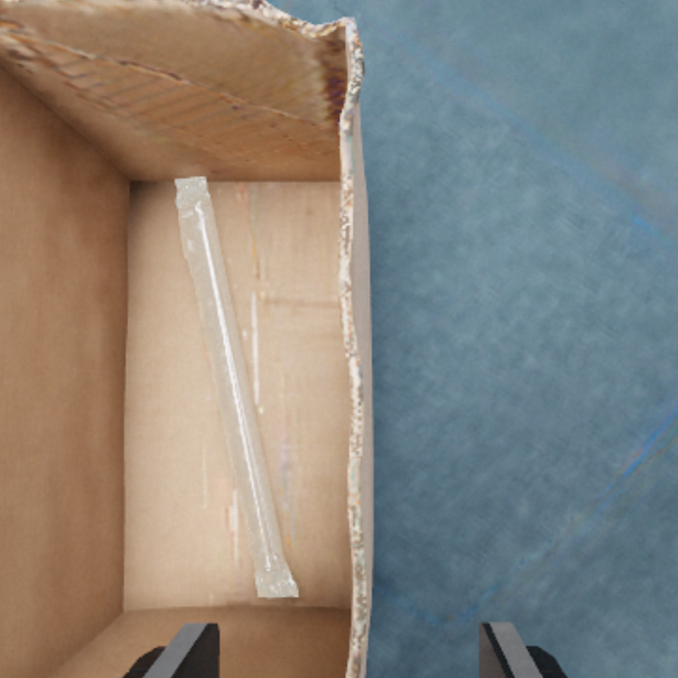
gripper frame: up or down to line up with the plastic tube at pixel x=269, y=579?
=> down
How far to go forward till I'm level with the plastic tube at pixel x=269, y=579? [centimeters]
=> 17.2
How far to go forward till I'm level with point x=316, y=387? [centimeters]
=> 18.1
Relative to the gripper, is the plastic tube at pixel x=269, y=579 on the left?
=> yes
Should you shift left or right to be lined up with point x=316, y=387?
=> left
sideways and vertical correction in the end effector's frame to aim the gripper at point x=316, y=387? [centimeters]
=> 2.5 to the left, 5.5 up
